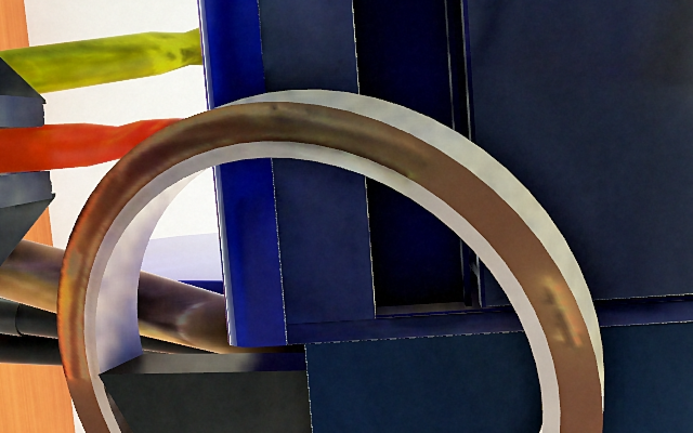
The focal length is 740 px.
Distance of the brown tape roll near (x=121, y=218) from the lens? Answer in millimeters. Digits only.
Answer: 115
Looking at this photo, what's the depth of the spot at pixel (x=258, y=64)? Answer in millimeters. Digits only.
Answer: 118
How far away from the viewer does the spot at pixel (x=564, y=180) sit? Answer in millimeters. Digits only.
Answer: 113
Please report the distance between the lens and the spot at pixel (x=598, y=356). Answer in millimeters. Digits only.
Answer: 100
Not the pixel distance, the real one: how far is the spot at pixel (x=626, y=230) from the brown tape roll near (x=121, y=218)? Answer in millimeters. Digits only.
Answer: 78
